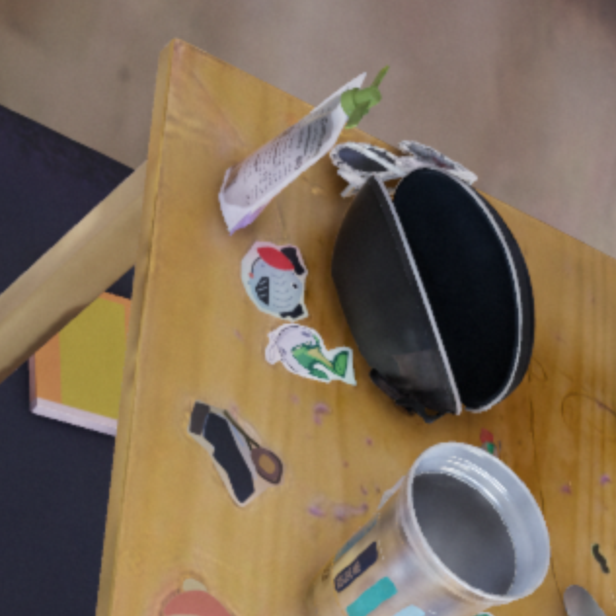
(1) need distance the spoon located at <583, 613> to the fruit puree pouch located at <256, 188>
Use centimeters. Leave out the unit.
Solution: 33
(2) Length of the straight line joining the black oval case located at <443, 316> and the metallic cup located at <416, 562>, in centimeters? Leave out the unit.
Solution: 30
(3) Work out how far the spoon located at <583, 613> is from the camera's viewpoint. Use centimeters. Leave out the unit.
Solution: 191
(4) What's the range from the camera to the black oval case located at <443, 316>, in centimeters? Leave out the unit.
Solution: 197
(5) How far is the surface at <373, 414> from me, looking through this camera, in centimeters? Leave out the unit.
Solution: 190
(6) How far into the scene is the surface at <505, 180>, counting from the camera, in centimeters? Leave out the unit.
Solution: 367
